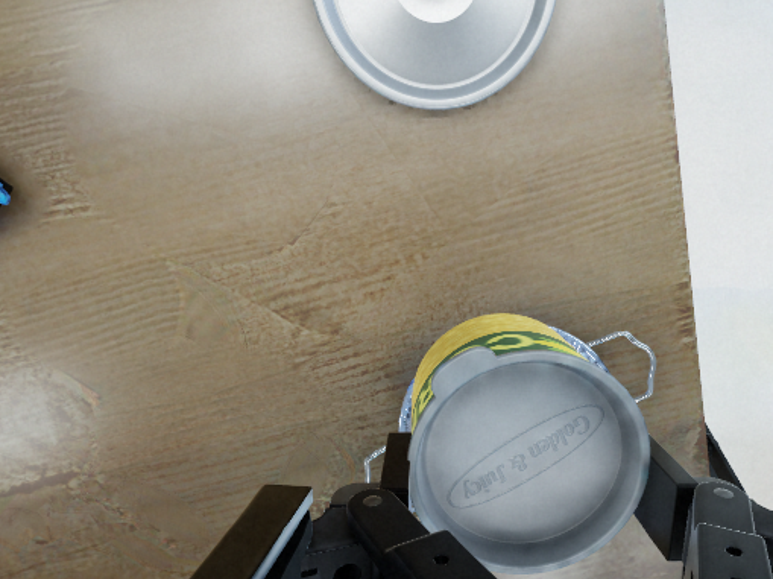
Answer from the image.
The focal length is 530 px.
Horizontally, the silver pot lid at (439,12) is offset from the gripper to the left.
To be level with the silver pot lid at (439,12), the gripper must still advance 8.6 cm.
